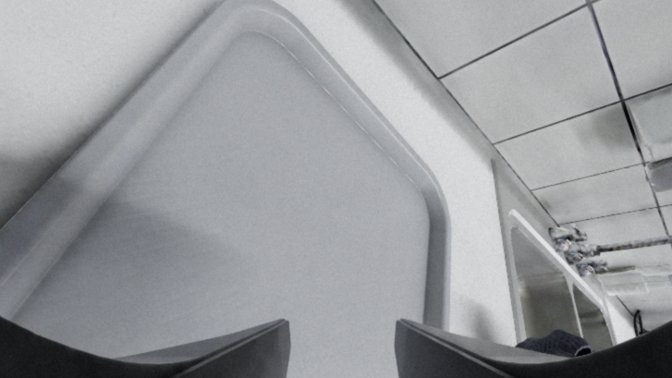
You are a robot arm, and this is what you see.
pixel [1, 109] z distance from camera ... 14.3 cm
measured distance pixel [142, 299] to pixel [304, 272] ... 9.8 cm
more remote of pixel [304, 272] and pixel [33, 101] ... Pixel [304, 272]
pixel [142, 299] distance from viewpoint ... 16.1 cm
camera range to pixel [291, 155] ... 25.2 cm
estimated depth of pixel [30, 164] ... 14.6 cm
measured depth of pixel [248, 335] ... 7.1 cm
